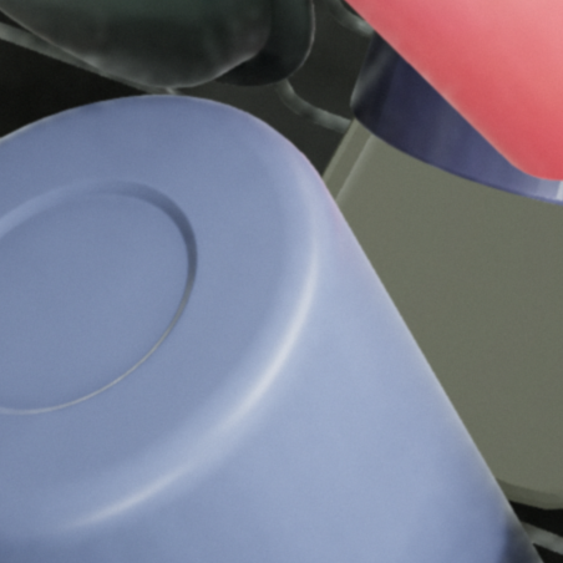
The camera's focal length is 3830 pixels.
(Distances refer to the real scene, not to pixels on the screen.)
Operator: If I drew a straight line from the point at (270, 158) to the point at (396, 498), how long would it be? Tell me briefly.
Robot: Just about 5.8 centimetres.
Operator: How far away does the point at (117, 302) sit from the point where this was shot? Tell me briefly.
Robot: Roughly 59.7 centimetres.
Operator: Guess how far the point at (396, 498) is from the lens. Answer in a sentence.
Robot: The point at (396, 498) sits about 60.8 centimetres away.
